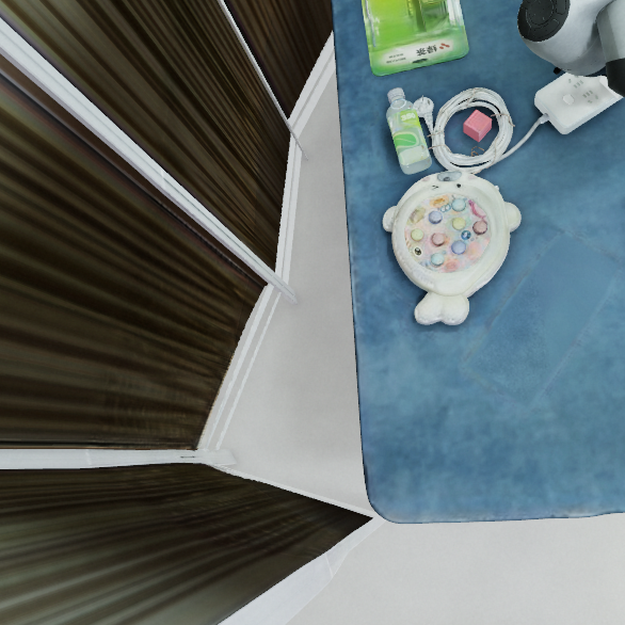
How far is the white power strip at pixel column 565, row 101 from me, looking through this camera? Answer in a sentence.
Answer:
Seen from the camera, the white power strip at pixel column 565, row 101 lies at a depth of 101.5 cm.
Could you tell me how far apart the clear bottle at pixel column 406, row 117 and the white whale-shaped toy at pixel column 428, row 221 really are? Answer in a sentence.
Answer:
The Euclidean distance from the clear bottle at pixel column 406, row 117 to the white whale-shaped toy at pixel column 428, row 221 measures 20.3 cm.
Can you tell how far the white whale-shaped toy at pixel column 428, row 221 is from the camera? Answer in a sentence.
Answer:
As far as I can tell, the white whale-shaped toy at pixel column 428, row 221 is 101.3 cm from the camera.
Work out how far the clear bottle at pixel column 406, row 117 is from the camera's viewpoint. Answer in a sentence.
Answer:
The clear bottle at pixel column 406, row 117 is at a depth of 105.4 cm.
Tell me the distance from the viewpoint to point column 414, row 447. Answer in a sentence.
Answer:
The camera's distance to point column 414, row 447 comes out to 98.0 cm.
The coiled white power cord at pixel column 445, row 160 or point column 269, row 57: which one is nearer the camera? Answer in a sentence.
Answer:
The nearer to the camera, of the coiled white power cord at pixel column 445, row 160 and point column 269, row 57, is the coiled white power cord at pixel column 445, row 160.
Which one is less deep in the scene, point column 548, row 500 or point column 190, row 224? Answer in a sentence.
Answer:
Of point column 548, row 500 and point column 190, row 224, the one in front from the camera's view is point column 548, row 500.
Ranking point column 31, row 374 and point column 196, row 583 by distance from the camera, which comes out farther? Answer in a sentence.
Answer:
Of point column 31, row 374 and point column 196, row 583, the camera is farther from point column 31, row 374.
